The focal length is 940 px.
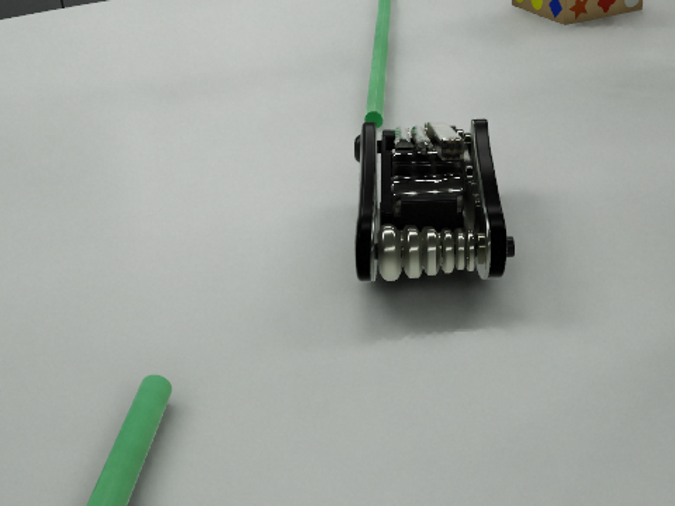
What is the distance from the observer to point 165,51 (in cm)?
51.9

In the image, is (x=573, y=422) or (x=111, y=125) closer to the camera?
(x=573, y=422)

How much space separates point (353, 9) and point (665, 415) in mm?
406

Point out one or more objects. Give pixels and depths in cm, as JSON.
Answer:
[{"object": "green stick", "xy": [125, 474], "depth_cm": 20.3}]

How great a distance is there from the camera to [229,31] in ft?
1.791

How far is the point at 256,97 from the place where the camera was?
439 millimetres

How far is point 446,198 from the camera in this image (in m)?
0.268

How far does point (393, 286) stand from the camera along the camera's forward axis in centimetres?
27.9

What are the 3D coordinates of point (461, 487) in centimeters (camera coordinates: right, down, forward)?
(2.7, 5.1, 20.3)

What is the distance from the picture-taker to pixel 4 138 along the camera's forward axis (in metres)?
0.413

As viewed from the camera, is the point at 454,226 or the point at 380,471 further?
the point at 454,226

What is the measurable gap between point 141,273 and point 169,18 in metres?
0.326

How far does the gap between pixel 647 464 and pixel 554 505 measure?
0.082 feet

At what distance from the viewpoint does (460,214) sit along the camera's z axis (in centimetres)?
28.1

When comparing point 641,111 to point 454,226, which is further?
point 641,111

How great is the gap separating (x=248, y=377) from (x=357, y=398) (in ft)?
0.100

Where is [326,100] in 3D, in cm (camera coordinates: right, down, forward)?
(-0.5, -7.0, 42.9)

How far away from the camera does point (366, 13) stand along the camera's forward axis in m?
0.562
